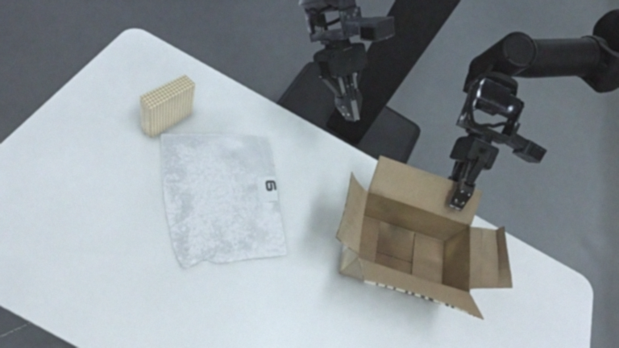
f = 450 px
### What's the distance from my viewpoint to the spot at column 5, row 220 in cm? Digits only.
74.1

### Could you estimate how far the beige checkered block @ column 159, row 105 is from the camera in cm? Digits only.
81.0

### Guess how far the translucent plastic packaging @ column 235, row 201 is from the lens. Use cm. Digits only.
86.8

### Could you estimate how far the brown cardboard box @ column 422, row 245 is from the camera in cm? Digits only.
93.9

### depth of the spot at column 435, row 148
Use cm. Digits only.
218.8

